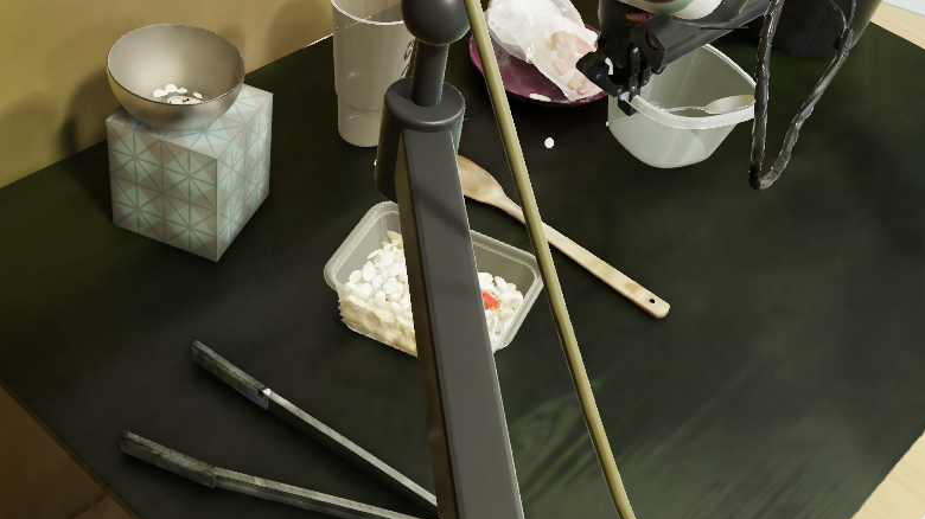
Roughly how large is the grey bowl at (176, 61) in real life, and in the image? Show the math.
True size ≈ 12.5 cm
Edge pixels: (107, 77), (244, 77)
Size in pixels = 244 − 107 = 137 px
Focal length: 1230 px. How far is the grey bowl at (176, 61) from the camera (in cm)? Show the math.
Distance = focal length × true size ÷ size in pixels = 1230 × 12.5 ÷ 137 = 112.2 cm
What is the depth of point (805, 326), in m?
1.221
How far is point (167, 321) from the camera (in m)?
1.122
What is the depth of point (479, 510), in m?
0.347
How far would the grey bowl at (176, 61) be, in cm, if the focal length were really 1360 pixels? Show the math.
Distance = focal length × true size ÷ size in pixels = 1360 × 12.5 ÷ 137 = 124.1 cm
